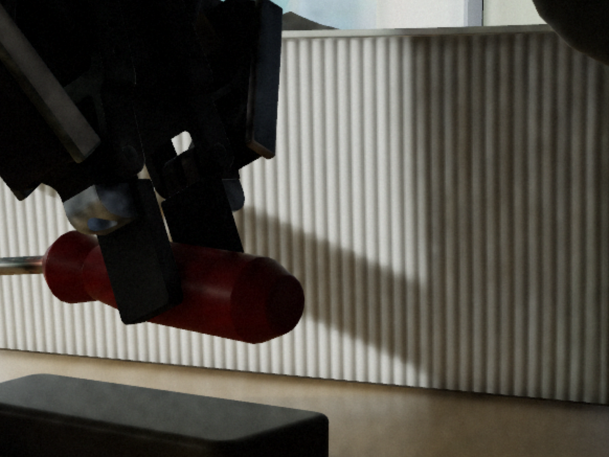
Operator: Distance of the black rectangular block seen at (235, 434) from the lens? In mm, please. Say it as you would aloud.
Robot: Four hundred eighty-one millimetres.
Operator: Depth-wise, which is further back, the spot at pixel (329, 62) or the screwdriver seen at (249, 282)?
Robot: The spot at pixel (329, 62).
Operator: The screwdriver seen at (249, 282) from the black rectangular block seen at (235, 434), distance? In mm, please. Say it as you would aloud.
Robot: Eighty-eight millimetres.
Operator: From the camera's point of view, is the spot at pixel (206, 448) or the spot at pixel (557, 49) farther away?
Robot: The spot at pixel (557, 49).
